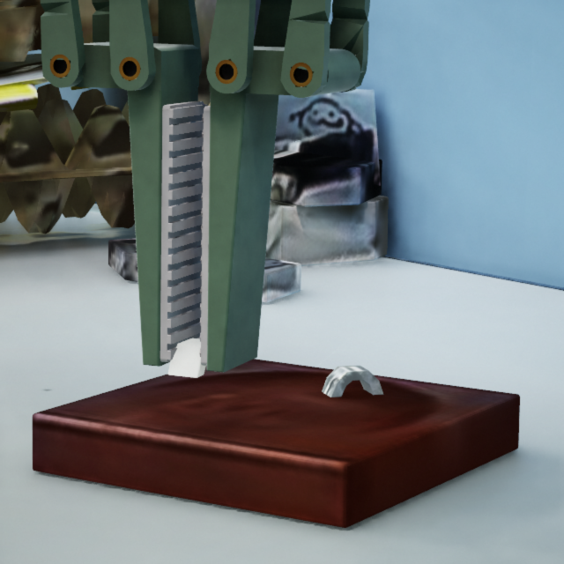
| depth of pixel (203, 10) | 107.2 centimeters |
| the brown wooden block located at (268, 452) depth | 49.3 centimeters |
| viewer distance to pixel (241, 211) | 49.2 centimeters |
| pixel (142, 241) depth (from camera) | 50.0 centimeters |
